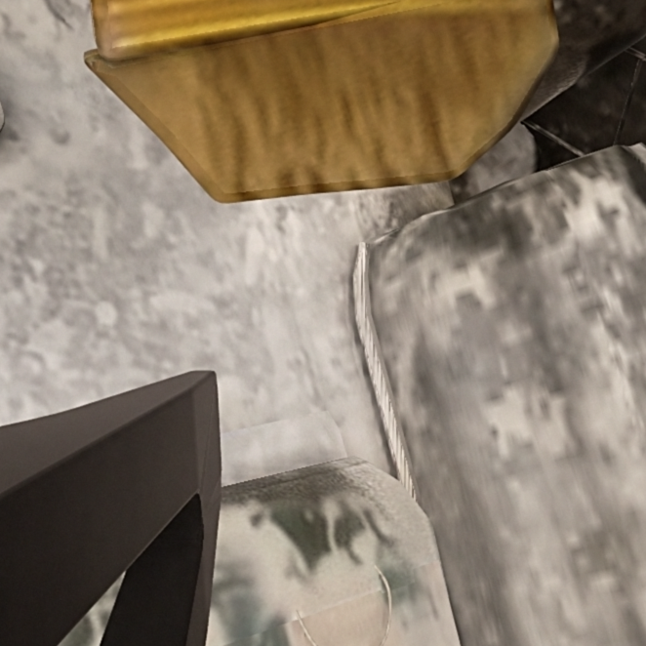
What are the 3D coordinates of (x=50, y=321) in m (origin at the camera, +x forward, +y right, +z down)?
(0.351, -0.094, -0.001)

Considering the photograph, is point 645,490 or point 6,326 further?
point 645,490

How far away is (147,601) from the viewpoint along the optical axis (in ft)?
0.297

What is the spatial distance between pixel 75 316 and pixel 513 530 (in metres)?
0.181

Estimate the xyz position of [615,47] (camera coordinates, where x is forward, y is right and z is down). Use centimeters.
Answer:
(45.9, 13.4, -12.6)

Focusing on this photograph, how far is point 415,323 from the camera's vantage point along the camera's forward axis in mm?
419

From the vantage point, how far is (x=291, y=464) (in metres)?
0.387

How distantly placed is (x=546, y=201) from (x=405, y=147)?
18.4 cm

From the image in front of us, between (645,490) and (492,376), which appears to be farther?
(492,376)

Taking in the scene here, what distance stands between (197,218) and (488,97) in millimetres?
201

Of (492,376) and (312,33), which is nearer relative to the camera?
(312,33)

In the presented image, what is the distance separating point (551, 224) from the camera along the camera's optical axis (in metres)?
0.389

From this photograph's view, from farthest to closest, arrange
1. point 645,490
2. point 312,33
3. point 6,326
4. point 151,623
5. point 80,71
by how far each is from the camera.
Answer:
point 80,71 > point 645,490 > point 6,326 > point 312,33 > point 151,623

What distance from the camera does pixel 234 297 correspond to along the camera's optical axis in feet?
1.312

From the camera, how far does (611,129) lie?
0.754 metres

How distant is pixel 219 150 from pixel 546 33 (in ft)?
0.246

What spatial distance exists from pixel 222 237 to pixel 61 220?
0.067 metres

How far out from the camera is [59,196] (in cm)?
36.8

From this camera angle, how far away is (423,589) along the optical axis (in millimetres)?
385

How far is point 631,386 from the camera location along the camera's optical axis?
37.5cm

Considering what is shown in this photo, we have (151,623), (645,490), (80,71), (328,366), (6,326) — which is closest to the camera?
(151,623)

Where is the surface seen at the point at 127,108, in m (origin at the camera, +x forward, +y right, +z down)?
(0.398, -0.077, -0.084)

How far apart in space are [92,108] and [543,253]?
7.17 inches
